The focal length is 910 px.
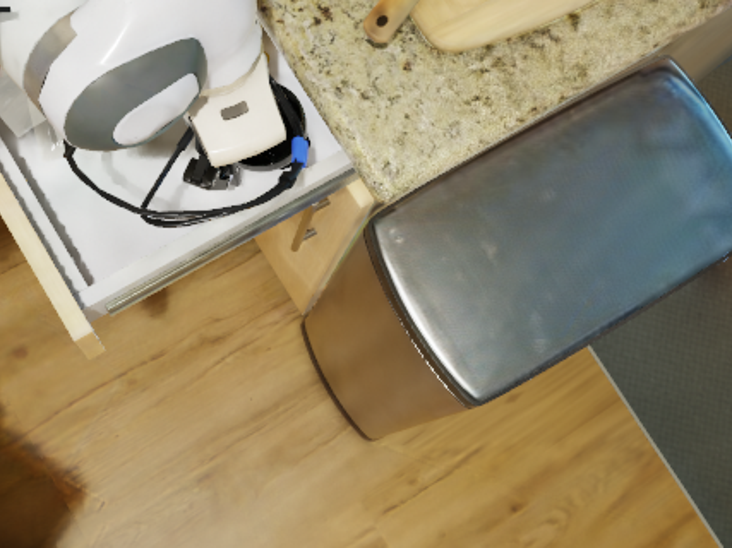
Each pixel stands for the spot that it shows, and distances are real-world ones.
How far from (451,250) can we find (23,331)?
87.2 centimetres

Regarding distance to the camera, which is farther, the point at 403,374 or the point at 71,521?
the point at 71,521

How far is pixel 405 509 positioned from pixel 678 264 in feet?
2.411

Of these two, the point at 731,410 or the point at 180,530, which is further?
the point at 731,410

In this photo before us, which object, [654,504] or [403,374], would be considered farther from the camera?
[654,504]

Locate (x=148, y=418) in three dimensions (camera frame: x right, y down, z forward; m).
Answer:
(-0.378, 0.251, 1.564)

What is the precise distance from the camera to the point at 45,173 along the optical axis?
90.0 cm

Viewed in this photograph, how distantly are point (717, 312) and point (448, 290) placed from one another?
990mm

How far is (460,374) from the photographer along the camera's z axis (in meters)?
1.015

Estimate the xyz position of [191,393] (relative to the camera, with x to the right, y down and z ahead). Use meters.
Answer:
(-0.308, 0.210, 1.588)

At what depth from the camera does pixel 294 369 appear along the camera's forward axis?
5.355 ft

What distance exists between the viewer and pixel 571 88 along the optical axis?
0.894m

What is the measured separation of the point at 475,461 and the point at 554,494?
0.158m

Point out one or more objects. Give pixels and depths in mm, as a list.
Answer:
- steel trash can (532, 230): 1068 mm
- wooden spatula (379, 33): 793 mm

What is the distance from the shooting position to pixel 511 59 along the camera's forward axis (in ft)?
2.909

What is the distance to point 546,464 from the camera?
1.678 meters

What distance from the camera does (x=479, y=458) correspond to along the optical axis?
165.7 centimetres

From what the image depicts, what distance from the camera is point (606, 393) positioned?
1.733 m
